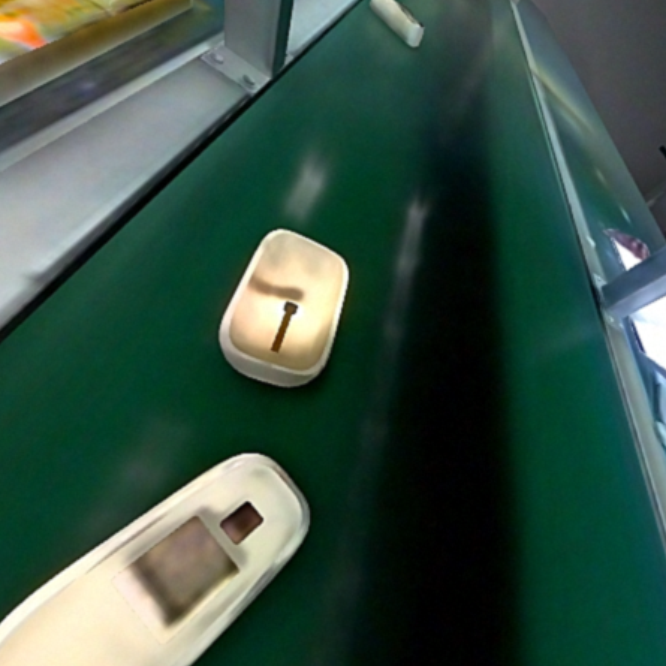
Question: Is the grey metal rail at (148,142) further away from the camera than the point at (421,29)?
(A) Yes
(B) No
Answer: (B)

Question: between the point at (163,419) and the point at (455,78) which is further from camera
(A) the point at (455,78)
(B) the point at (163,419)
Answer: (A)

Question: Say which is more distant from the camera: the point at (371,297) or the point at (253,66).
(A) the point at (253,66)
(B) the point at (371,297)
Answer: (A)

